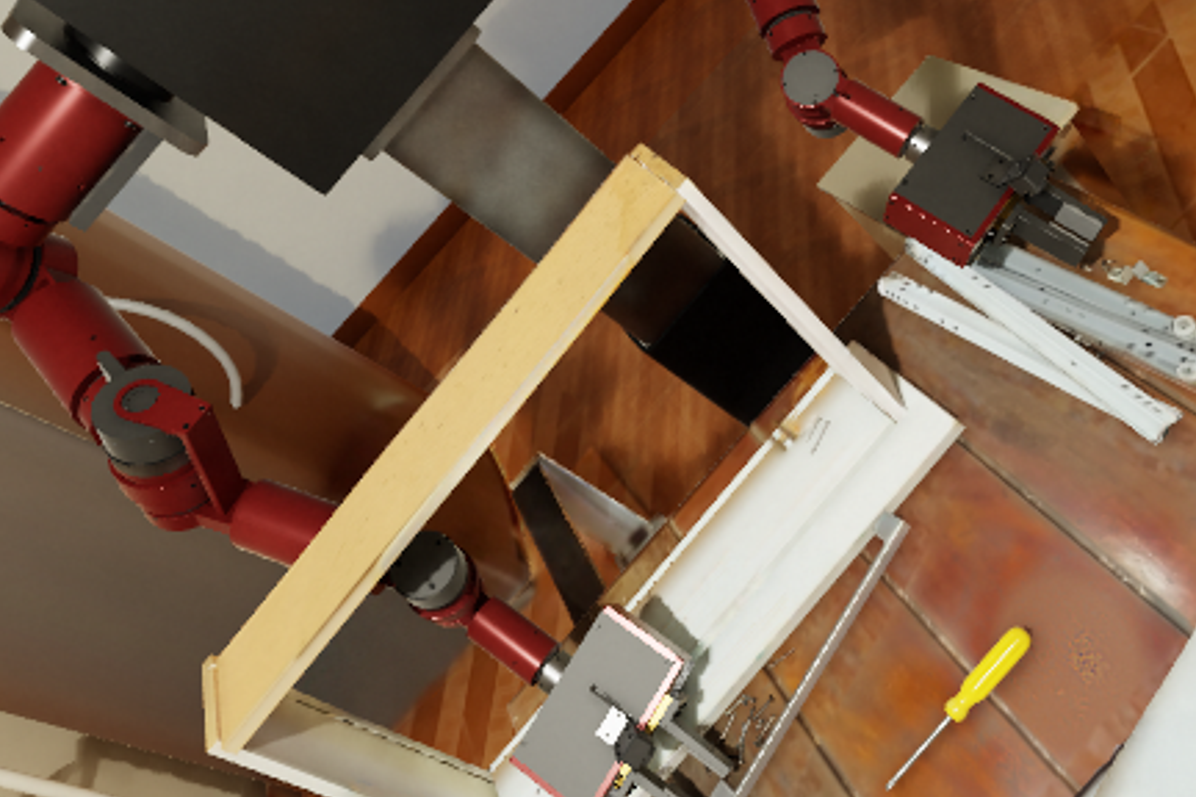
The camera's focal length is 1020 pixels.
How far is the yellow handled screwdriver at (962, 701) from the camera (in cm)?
76.4
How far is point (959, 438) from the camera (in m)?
0.90
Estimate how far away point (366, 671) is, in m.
2.27
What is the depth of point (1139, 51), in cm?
207.6
